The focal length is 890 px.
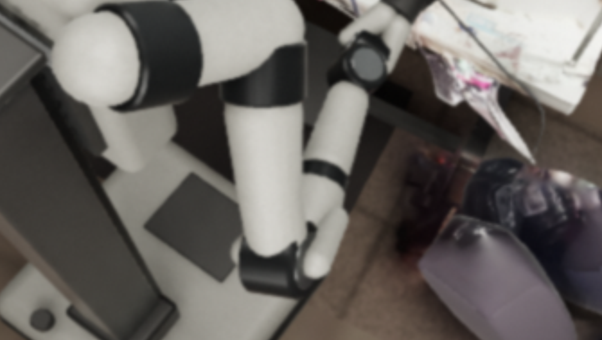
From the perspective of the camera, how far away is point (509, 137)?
1.514 metres

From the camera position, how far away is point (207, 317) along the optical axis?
72.02 inches

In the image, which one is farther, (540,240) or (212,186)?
(212,186)

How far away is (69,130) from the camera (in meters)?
1.043

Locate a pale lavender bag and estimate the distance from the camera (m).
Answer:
(493, 294), 1.657 m

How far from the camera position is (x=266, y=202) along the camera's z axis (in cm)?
94.9

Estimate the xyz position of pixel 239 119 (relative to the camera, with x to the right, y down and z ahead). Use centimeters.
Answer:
(-6.0, -5.1, 91.5)

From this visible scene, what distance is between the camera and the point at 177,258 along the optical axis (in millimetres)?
1873

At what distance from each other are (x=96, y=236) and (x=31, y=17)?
45.3 centimetres

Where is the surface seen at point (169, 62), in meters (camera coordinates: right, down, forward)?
(-0.110, -0.093, 0.794)

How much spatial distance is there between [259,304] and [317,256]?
2.844 feet

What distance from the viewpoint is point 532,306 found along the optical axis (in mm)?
1681

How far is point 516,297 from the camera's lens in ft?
5.442

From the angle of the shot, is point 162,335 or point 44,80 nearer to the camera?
point 44,80

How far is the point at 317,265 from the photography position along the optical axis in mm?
993

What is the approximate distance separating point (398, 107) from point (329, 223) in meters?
1.211

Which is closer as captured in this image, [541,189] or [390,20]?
[390,20]

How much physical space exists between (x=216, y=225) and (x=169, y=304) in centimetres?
20.8
